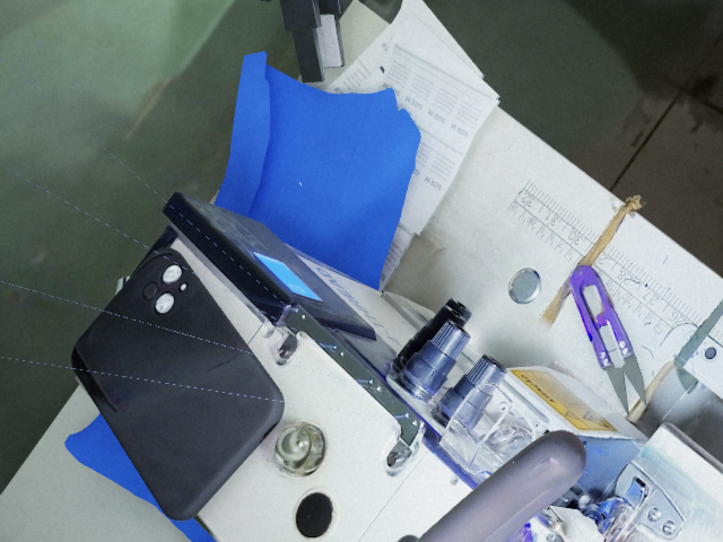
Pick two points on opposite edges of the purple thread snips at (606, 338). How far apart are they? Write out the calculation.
True span ≈ 2.4 cm
Opposite edges: (592, 345), (625, 331)
Span in pixels = √((625 − 592)² + (345 − 331)²) = 36 px
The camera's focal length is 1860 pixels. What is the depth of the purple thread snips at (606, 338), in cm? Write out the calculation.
Depth = focal length × true span / span in pixels = 1860 × 2.4 / 36 = 124.0 cm
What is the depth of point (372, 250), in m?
1.339
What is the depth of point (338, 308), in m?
1.084
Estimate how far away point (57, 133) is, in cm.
177.3
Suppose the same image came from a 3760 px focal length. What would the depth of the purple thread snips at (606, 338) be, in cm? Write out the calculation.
Depth = focal length × true span / span in pixels = 3760 × 2.4 / 36 = 250.7 cm
